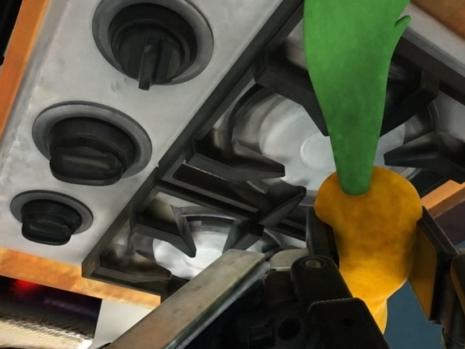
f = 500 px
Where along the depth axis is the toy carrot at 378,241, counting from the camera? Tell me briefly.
Around 146 mm.
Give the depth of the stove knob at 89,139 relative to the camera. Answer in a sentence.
It's 244 mm away.
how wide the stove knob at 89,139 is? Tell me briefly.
Best guess: 42 mm.
